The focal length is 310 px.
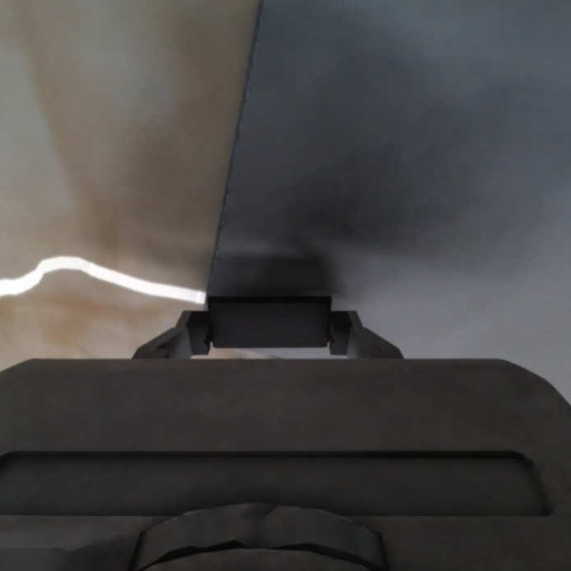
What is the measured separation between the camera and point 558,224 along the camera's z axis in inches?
6.48

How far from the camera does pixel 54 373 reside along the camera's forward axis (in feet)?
0.350

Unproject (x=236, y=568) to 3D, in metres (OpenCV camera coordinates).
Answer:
(-0.009, 0.048, 0.053)

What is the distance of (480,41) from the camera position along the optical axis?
125 millimetres

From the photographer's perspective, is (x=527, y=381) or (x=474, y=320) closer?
(x=527, y=381)

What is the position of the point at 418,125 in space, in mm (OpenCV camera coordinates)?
(59, -72, 139)

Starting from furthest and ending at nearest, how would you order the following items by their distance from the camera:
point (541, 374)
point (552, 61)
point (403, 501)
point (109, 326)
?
1. point (541, 374)
2. point (109, 326)
3. point (552, 61)
4. point (403, 501)

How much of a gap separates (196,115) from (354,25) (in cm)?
7.4

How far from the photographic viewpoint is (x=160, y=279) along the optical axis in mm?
176

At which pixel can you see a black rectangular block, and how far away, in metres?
(278, 316), 0.161 metres

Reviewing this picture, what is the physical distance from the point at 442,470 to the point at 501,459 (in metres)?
0.018

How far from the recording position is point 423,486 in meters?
0.081

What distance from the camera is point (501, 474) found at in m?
0.084

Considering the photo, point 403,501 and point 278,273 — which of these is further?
point 278,273

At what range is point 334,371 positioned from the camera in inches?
4.37

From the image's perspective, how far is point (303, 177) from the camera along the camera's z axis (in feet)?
0.486

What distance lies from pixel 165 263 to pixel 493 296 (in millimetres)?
191

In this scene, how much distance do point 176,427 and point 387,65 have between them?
157 millimetres
